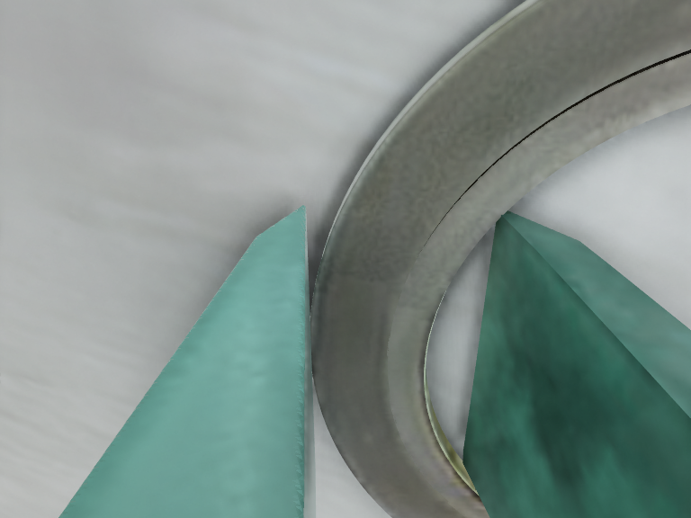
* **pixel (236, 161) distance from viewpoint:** 7.2 cm
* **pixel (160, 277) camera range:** 8.2 cm
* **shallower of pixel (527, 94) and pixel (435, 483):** Pixel (527, 94)
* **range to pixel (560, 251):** 6.1 cm
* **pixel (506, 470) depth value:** 7.6 cm
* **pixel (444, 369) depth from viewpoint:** 8.6 cm
